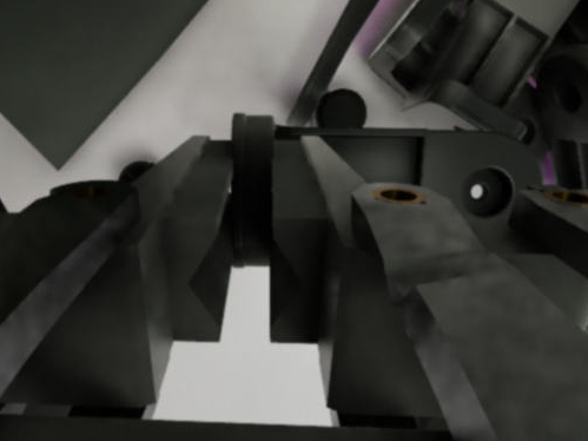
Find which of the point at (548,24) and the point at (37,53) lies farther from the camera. point at (548,24)
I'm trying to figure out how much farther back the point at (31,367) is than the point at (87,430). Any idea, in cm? 2.8
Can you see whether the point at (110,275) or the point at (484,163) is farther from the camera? point at (484,163)
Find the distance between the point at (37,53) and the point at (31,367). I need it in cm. 11.7
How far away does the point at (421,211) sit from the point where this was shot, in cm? 4.7
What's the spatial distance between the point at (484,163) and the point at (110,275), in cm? 11.3
